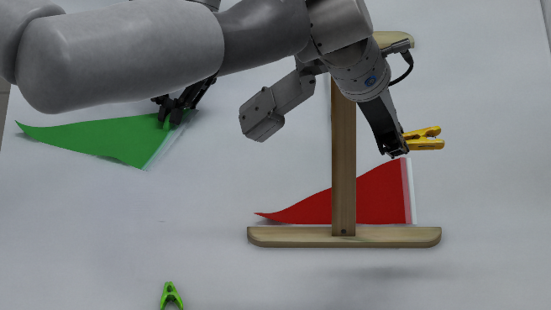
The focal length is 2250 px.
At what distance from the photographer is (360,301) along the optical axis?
2.521m

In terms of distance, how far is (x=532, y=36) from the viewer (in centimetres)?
297.2

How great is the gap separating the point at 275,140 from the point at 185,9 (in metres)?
0.710

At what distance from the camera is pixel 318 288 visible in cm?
253.9

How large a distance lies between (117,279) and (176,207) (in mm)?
151

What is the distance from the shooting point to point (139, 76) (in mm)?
2040

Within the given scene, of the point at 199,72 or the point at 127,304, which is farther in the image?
the point at 127,304

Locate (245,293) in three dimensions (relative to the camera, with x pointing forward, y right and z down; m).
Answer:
(2.532, -0.034, 0.156)

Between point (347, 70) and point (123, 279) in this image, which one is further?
point (123, 279)

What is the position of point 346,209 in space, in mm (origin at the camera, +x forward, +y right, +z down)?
(2579, 81, 63)

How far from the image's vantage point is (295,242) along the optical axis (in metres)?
2.594

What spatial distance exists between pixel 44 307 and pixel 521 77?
0.739 meters

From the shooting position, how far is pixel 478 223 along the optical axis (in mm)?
2638

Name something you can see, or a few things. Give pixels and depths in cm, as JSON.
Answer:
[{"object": "wooden stand", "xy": [335, 234], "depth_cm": 260.0}, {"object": "red triangle flag", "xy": [390, 186], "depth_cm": 269.3}, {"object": "green triangle flag", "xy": [112, 138], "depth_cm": 277.5}, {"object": "green clip", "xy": [173, 294], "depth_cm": 251.2}, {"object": "yellow clip", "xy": [417, 135], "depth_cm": 246.3}]

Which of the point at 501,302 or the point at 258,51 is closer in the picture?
the point at 258,51

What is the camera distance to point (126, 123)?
110.21 inches

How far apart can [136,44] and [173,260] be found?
592 mm

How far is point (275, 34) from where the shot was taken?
214.5 cm
